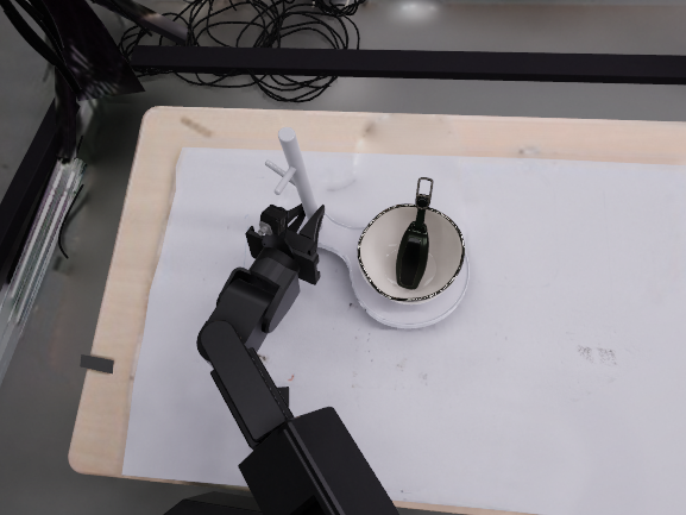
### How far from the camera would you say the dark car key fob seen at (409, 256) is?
750 millimeters

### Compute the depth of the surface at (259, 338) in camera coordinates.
702 millimeters

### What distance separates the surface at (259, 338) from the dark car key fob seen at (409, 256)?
224 millimeters

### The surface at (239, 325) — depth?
671 millimeters

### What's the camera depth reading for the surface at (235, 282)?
702 millimeters

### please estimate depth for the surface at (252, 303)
683 millimeters

